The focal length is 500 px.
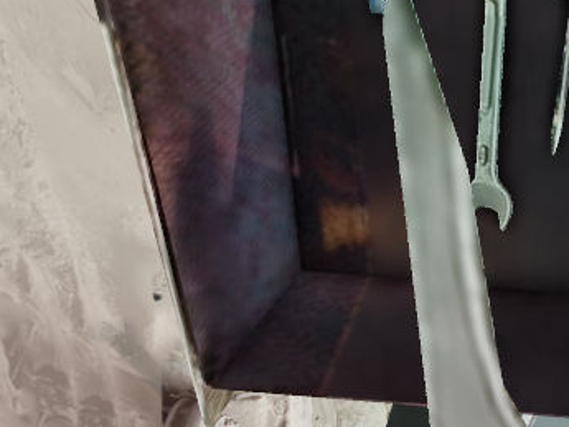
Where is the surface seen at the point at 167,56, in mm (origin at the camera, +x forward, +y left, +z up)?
(237, 35, 58)

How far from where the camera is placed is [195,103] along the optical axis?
255 millimetres

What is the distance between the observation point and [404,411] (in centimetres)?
42.5

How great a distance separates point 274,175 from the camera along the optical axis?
0.33 metres

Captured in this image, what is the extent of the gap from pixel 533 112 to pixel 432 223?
10.09 inches

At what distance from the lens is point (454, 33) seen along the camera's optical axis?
0.926ft

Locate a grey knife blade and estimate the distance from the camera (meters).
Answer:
[467, 409], 0.069 meters

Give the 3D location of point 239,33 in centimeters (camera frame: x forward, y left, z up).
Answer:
(28.9, 1.1, 8.6)

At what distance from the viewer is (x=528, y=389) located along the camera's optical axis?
21.7 cm

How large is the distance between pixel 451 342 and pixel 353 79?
0.875ft

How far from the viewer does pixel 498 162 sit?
0.29 m

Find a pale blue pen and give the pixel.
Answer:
[376, 2]

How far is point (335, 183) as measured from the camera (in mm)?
342

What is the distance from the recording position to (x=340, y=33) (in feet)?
1.01
